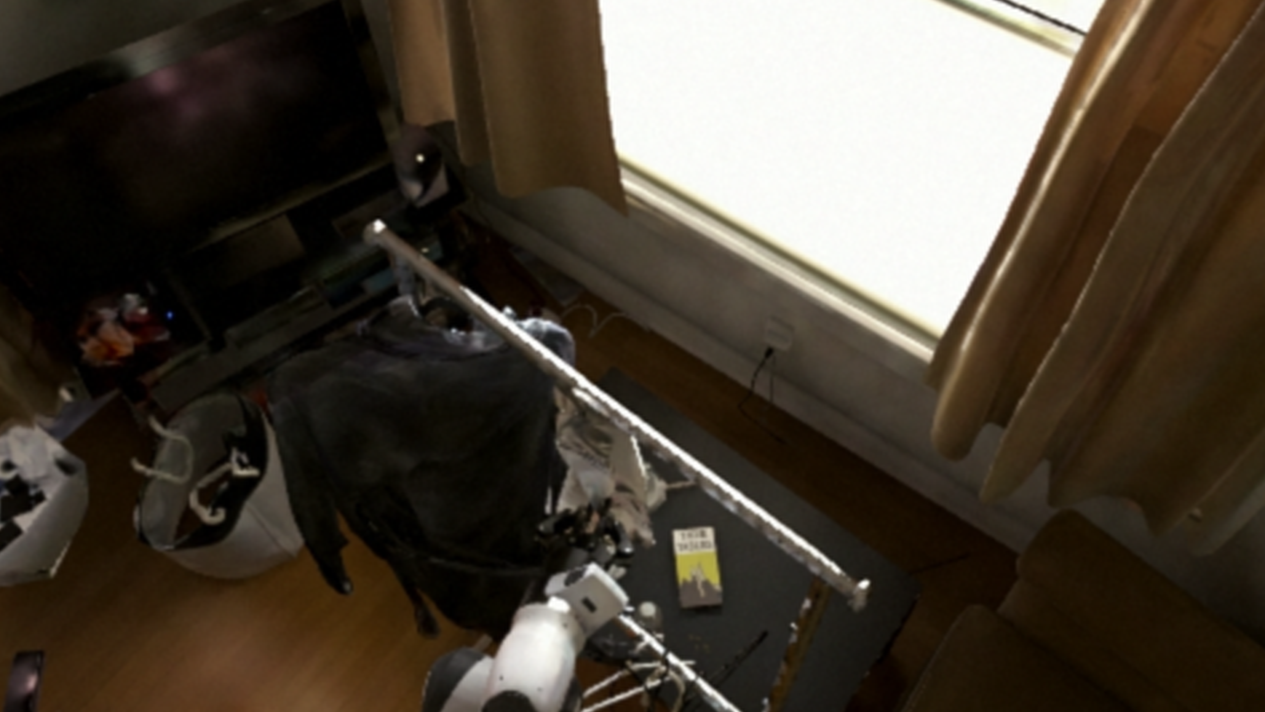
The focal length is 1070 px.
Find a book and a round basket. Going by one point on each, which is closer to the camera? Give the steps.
Book: at (702, 566), depth: about 237.6 cm
Round basket: at (231, 542), depth: about 262.3 cm
Comparison: 237.6 < 262.3
Answer: book
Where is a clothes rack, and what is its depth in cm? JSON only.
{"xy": [814, 603], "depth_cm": 121.7}
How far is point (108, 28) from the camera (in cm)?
257.6
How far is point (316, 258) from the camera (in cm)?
277.6
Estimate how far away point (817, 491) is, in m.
2.986
